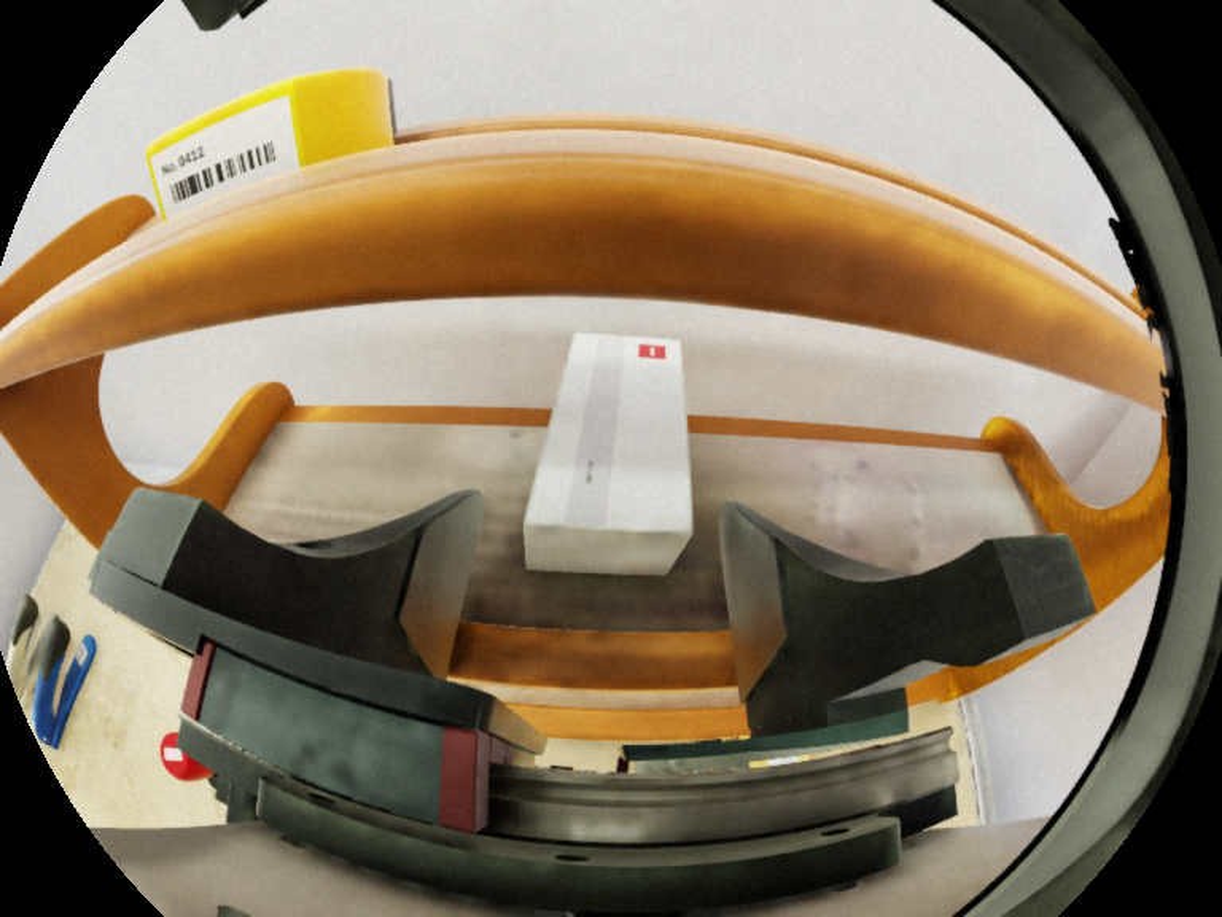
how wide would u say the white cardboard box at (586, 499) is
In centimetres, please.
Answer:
5.2
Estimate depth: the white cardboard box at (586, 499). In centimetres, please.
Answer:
13.8
